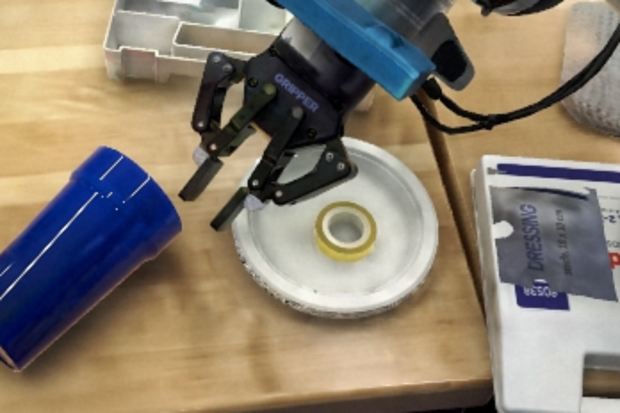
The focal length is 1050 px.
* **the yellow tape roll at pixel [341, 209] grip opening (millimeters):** 45
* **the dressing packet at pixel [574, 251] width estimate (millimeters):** 83
